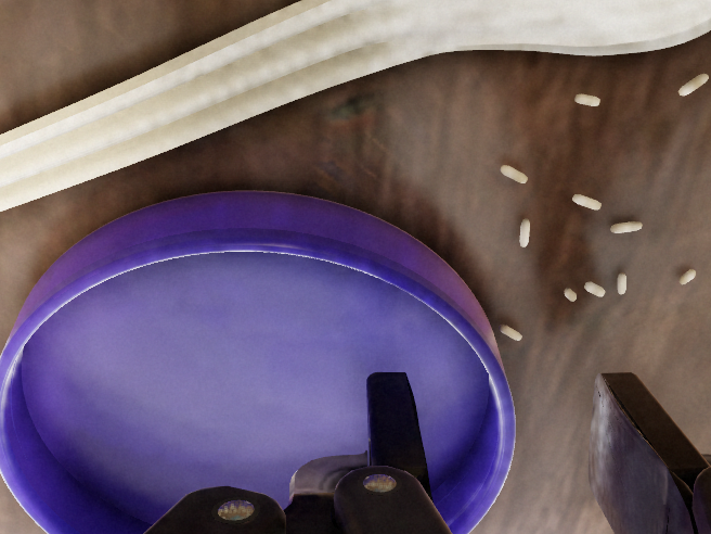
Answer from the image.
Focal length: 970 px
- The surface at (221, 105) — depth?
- Roughly 144 mm.
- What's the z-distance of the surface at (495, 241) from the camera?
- Roughly 166 mm.
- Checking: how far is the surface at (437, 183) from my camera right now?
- Roughly 159 mm.
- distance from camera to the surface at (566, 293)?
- Roughly 171 mm.
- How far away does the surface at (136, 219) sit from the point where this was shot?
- Roughly 154 mm.
